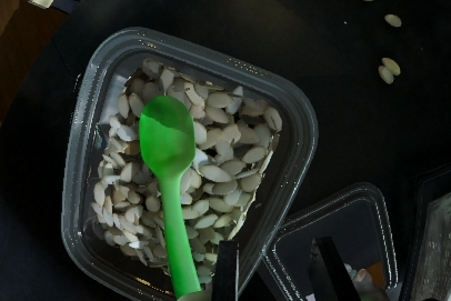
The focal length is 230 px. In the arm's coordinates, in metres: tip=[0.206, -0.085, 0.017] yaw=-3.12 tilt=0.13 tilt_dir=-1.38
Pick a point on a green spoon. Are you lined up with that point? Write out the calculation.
Green spoon: pixel (168, 138)
Going straight down, the gripper lands at: (267, 214)
Offset right in the image ≈ -0.059 m
Offset up in the image ≈ 0.043 m
Image right, in the arm's axes = (cos(yaw), sin(yaw)) = (cos(-3.12), sin(-3.12)) = (-1.000, -0.022)
Image up, in the arm's axes = (-sin(yaw), cos(yaw)) = (0.022, -1.000)
Move = offset right × image right + offset up × image up = -0.059 × (-1.000, -0.022) + 0.043 × (0.022, -1.000) = (0.060, -0.042) m
New position = tip + move = (0.206, -0.085) + (0.060, -0.042) = (0.266, -0.127) m
Distance to move = √(0.060² + (-0.042)²) = 0.073 m
Lined up (within 0.02 m)? 0.073 ≥ 0.02, so no
